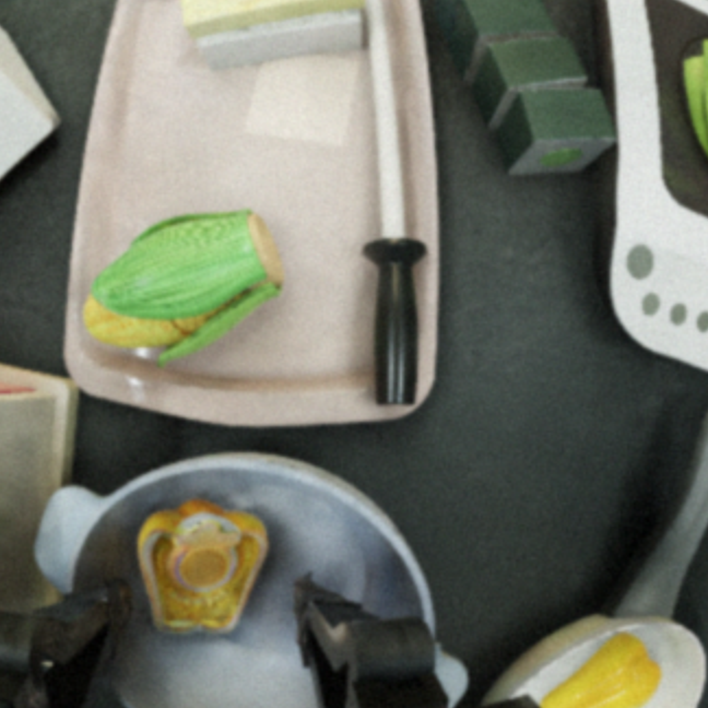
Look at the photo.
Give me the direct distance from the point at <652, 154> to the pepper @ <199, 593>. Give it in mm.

243

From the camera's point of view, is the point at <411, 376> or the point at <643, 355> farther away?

point at <643, 355>

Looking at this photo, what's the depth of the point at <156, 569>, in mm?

161

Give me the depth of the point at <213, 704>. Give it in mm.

160

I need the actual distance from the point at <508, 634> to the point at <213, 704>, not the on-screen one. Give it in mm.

127

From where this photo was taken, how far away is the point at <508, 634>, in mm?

192

